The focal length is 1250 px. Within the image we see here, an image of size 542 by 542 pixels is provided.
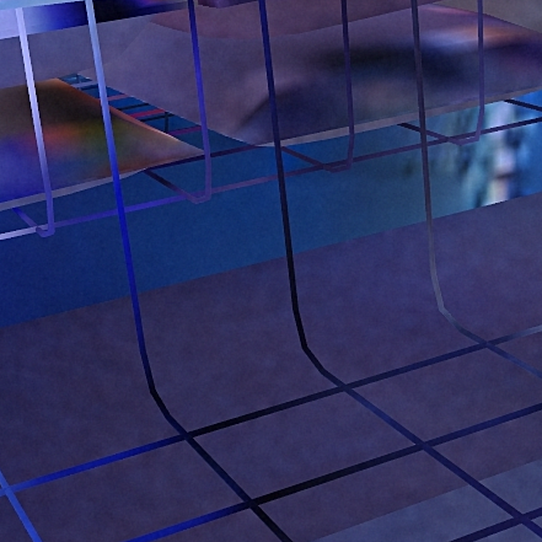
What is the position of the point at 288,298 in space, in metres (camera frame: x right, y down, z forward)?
(0.009, 0.015, 0.683)

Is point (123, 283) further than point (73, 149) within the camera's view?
Yes

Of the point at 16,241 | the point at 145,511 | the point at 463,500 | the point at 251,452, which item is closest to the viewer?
the point at 463,500

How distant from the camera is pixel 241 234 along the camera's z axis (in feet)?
2.756

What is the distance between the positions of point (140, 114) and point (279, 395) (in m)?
0.297

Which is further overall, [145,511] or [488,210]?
[488,210]

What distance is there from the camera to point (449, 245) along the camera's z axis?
2.415 feet

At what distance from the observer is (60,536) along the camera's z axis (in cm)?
47.6

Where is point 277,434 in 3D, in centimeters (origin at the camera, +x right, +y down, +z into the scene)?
(0.3, 6.9, 53.4)

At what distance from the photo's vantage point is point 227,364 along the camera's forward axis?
0.608m

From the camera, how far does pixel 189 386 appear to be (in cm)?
58.9

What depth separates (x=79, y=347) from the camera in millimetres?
648

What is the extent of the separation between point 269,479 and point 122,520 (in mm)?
60

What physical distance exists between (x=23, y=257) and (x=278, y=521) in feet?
1.189

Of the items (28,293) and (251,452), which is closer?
(251,452)

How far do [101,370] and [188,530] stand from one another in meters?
0.164

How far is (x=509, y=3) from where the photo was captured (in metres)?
0.296

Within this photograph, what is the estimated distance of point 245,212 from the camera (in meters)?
0.837

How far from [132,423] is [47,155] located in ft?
1.184

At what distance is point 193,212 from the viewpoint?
0.821 m

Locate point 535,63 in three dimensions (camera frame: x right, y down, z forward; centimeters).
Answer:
(5.1, -4.0, 24.1)

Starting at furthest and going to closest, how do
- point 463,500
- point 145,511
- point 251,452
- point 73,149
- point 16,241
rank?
point 16,241 → point 251,452 → point 145,511 → point 463,500 → point 73,149

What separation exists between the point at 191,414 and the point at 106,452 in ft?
0.146
